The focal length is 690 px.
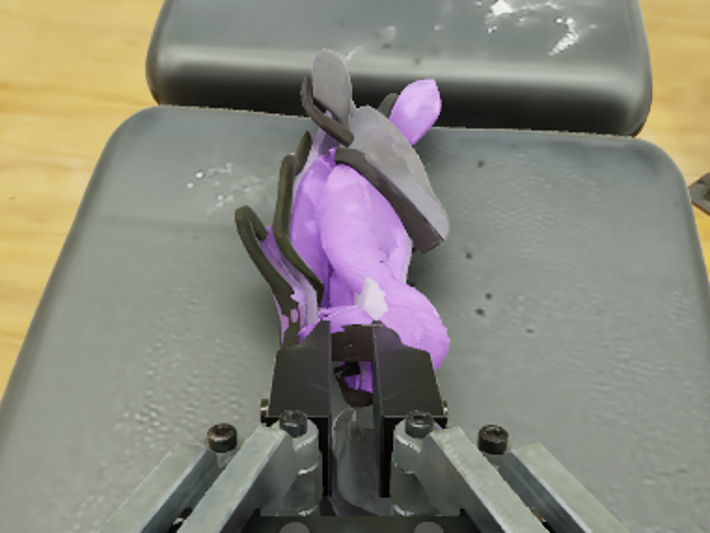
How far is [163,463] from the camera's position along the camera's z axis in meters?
0.107

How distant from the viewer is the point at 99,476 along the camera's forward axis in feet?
0.649

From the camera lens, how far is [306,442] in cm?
12.4

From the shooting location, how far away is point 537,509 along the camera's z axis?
10.7 centimetres

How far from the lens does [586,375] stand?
0.219m

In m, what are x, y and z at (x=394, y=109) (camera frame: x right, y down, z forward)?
(0.014, -0.059, 0.258)

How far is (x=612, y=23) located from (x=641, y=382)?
0.180m

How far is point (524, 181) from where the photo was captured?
0.857ft

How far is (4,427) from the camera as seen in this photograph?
0.208 meters

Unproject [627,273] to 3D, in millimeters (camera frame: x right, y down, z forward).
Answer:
(94, 2, 241)

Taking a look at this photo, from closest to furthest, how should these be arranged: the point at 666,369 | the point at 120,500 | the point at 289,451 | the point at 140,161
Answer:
1. the point at 289,451
2. the point at 120,500
3. the point at 666,369
4. the point at 140,161

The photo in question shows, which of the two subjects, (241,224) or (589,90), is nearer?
(241,224)

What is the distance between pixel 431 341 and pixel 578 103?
16.9 centimetres

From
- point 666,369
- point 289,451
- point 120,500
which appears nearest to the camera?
point 289,451

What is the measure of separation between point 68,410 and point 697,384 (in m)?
0.196

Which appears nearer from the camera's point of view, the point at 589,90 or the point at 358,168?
the point at 358,168

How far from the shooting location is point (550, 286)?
0.237 m

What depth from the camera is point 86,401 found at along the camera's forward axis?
211 mm

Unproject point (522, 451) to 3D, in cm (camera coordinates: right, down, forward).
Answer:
(2.7, 3.0, 11.1)

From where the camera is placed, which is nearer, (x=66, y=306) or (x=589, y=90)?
(x=66, y=306)

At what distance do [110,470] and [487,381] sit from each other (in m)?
0.116

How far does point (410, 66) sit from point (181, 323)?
0.511ft

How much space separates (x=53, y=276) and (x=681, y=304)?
0.217 m
